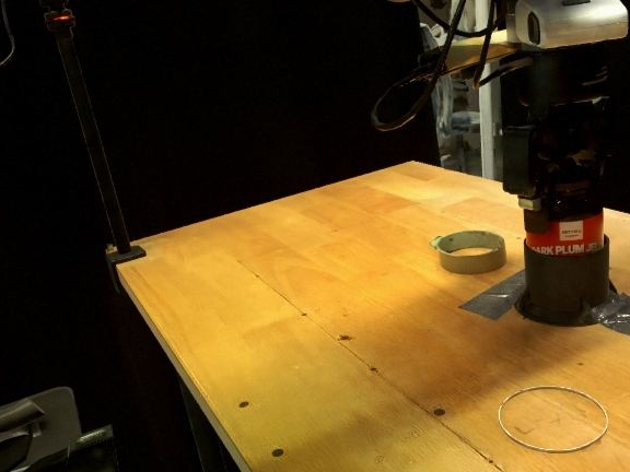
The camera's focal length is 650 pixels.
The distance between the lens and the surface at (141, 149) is 1.086 metres.
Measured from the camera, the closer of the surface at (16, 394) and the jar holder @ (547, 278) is the jar holder @ (547, 278).
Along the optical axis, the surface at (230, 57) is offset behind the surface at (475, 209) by 0.159 metres.
